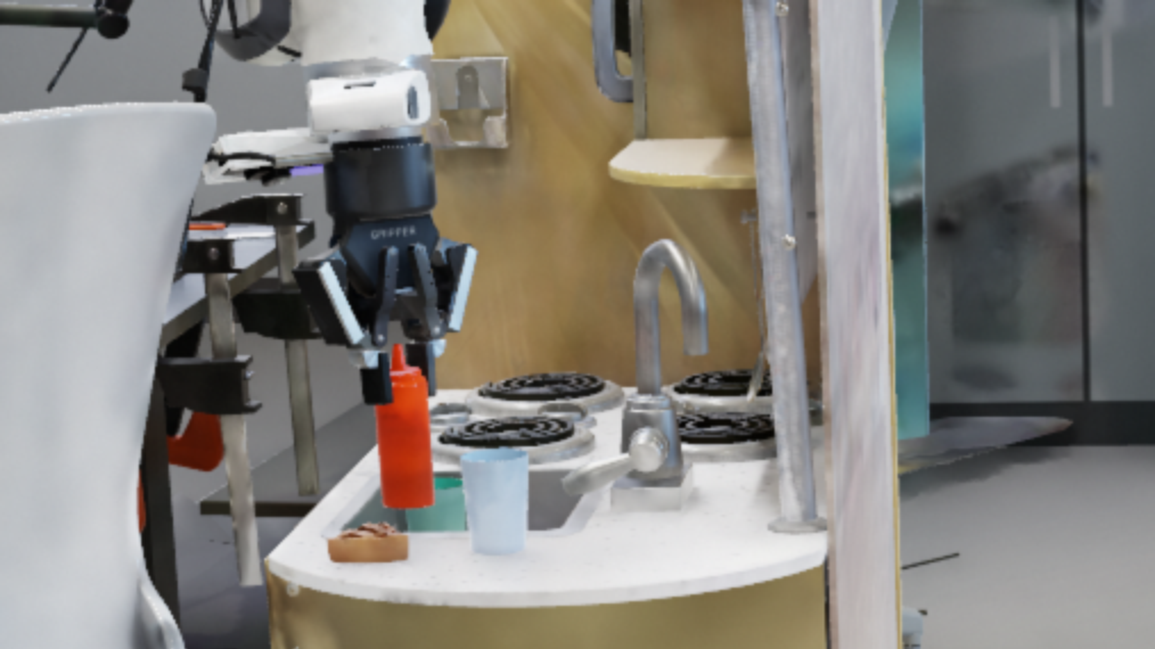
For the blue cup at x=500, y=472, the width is 0.04 m.
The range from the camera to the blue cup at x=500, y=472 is 2.53 m.
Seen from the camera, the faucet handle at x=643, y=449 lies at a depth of 2.65 m.
